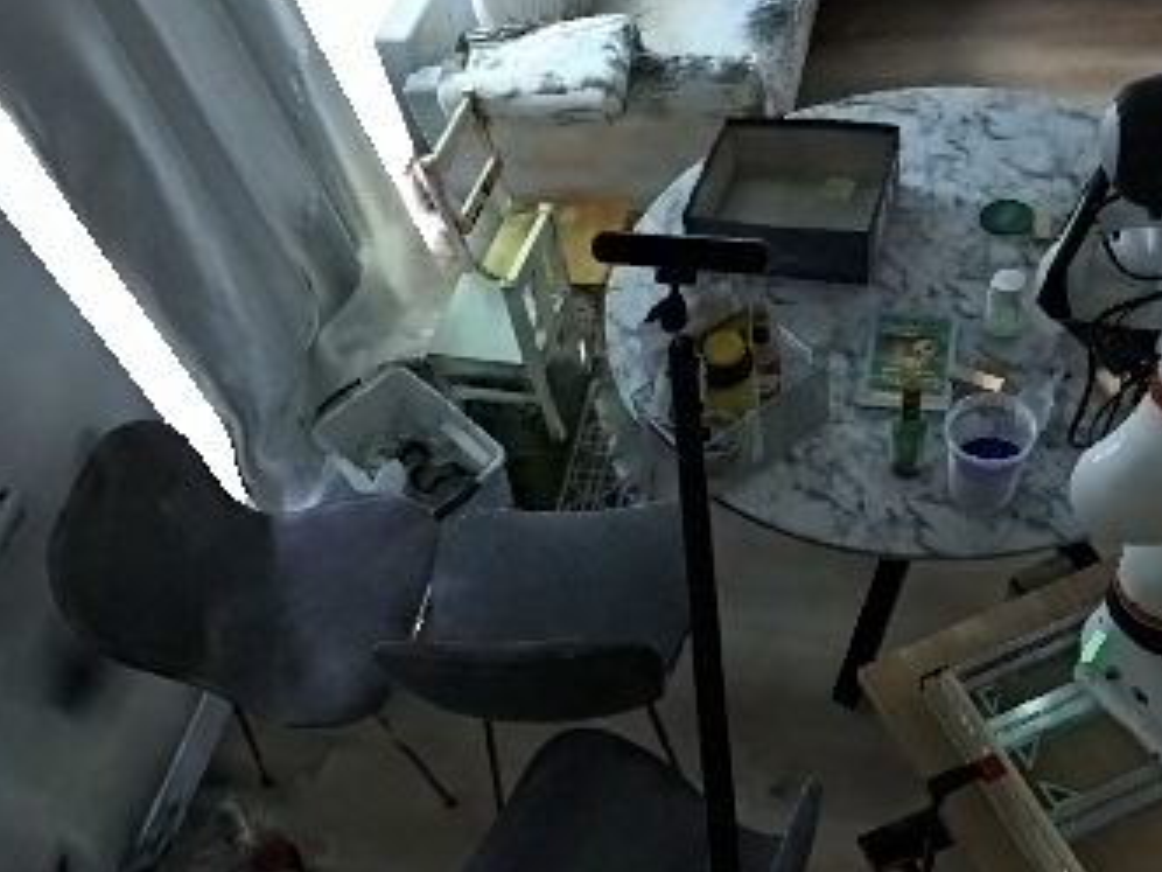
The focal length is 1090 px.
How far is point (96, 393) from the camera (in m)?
1.966
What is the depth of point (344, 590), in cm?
198.0
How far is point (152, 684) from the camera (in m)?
2.171
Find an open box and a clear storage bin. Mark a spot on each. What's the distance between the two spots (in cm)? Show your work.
Open box: pixel (750, 180), depth ~ 200.1 cm
Clear storage bin: pixel (813, 411), depth ~ 160.9 cm
Offset across the image ~ 45.2 cm
Depth offset = 200.1 - 160.9 = 39.2 cm
Straight-line distance = sqrt(offset across the image**2 + depth offset**2) = sqrt(45.2**2 + 39.2**2) = 59.8 cm
